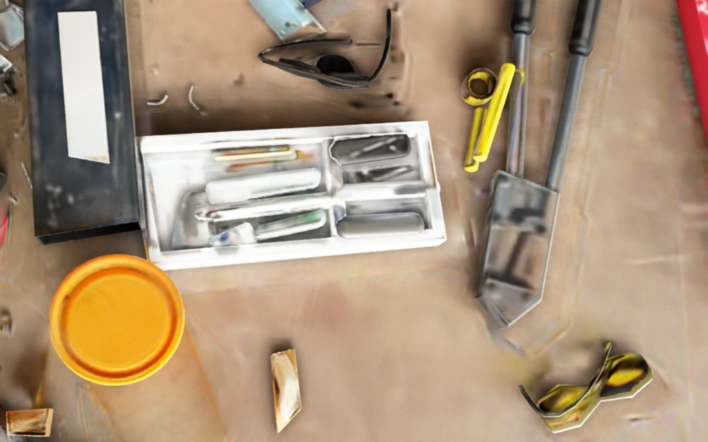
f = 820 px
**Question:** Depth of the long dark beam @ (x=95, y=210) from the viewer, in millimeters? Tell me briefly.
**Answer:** I'd say 856 mm.

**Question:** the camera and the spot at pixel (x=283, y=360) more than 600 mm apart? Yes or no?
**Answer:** yes

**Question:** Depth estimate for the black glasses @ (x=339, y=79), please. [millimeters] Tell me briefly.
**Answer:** The camera is 944 mm from the black glasses @ (x=339, y=79).

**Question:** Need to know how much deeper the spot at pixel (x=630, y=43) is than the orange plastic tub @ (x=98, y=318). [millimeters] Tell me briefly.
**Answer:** Roughly 295 mm.

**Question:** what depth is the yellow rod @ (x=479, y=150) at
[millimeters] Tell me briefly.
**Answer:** Depth: 956 mm.

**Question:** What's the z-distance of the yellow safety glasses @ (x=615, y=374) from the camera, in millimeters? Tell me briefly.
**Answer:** Close to 941 mm.

